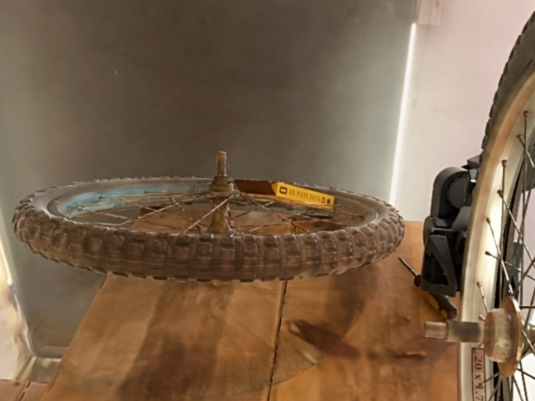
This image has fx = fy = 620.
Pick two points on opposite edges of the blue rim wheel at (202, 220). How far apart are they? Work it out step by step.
Physical size ≈ 46.8 cm
Opposite edges: (15, 234), (393, 206)
Apparent size = √((393 − 15)² + (234 − 206)²) = 379 px
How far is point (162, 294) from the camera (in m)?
0.833
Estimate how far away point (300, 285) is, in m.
0.866
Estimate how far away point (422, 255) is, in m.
0.947
